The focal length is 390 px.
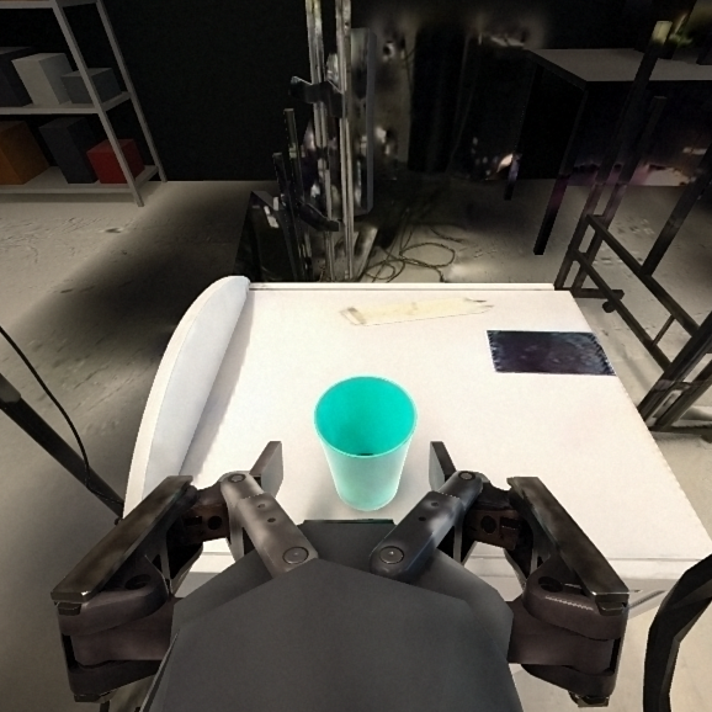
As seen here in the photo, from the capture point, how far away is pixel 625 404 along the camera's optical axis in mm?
266

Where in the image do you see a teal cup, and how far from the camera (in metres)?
(376, 407), 0.214 metres

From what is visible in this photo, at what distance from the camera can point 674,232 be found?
1.008 meters

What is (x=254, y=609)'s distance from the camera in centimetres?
6.6

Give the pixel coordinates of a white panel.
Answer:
[170,431]

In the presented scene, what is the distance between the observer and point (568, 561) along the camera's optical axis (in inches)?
3.95

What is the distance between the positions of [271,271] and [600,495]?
1.659m

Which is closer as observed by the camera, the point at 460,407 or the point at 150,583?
the point at 150,583

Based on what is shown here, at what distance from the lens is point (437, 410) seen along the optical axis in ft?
0.878

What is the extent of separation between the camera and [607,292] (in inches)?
50.36

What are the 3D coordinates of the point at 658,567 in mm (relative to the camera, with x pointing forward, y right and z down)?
(190, 154, 107)

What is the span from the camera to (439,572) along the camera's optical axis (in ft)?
0.339

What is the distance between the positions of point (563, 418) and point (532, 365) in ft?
0.165

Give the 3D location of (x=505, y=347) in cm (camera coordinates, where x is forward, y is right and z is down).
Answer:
(31.0, 12.0, -0.6)

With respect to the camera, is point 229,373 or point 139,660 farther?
point 229,373

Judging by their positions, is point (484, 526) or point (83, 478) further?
point (83, 478)

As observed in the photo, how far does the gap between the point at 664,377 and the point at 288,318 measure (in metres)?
1.066

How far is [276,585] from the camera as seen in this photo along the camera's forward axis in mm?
69

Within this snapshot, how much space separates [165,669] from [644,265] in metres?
1.368
